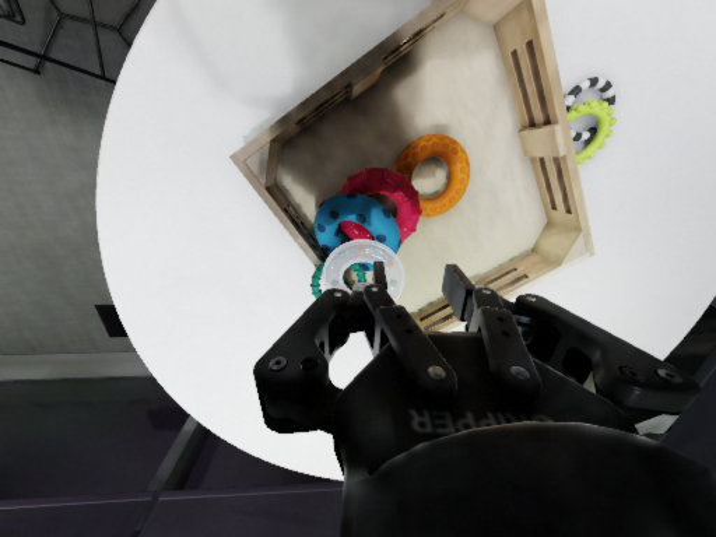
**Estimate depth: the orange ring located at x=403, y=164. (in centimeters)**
approx. 26.2 cm

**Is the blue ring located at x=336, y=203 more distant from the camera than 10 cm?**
yes

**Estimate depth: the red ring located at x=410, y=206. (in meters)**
approx. 0.252 m

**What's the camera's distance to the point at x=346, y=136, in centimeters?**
approx. 26.6 cm

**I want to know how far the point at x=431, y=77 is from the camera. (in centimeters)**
approx. 25.1 cm

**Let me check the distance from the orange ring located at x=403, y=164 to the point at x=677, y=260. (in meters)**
approx. 0.456 m

